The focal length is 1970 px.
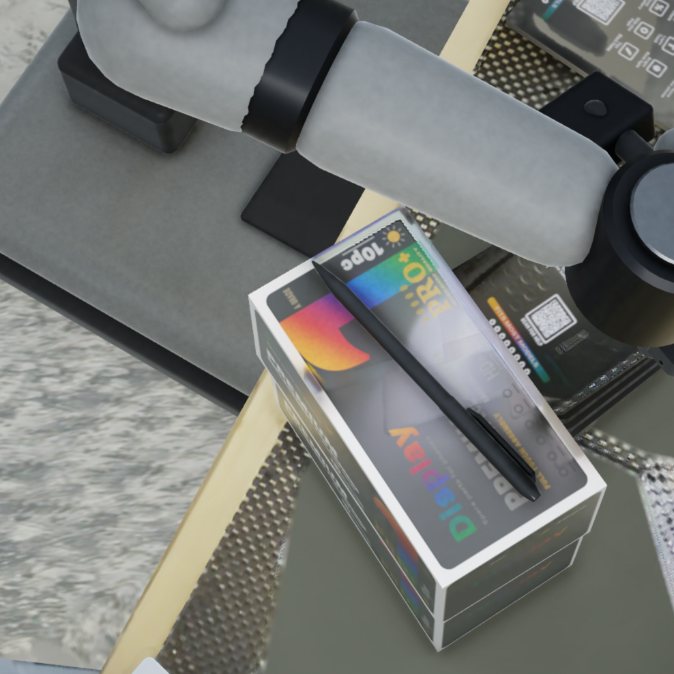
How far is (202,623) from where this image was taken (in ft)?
3.946

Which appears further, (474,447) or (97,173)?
(97,173)

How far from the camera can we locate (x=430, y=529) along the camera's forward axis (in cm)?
100.6

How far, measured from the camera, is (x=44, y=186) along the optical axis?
1952mm

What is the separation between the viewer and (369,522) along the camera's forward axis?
1112 mm

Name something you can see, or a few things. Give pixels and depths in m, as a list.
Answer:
- black pen [471,425]: 1.014 m

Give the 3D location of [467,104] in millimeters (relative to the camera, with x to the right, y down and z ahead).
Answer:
(51, -91, 765)

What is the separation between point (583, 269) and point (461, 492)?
254 mm

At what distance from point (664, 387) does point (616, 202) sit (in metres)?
0.498

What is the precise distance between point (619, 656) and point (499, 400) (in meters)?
0.241

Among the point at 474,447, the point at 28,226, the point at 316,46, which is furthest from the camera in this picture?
the point at 28,226

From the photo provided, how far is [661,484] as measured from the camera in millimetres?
1221

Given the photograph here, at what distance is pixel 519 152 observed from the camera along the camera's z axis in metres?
0.762

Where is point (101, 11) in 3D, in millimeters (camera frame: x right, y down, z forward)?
(-91, -126, 763)

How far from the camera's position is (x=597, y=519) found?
121.6cm

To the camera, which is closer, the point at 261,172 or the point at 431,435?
the point at 431,435

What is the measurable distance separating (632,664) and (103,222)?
0.910 m

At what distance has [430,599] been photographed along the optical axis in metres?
1.065
